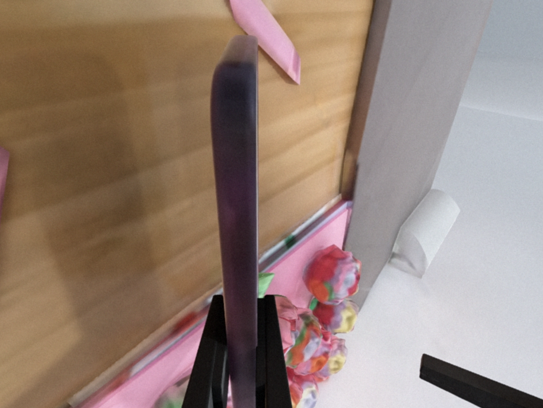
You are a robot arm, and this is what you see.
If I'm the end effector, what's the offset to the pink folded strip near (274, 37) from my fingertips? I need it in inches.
To get to the pink folded strip near (274, 37): 0.6 inches right, 4.0 inches up and 4.1 inches forward.

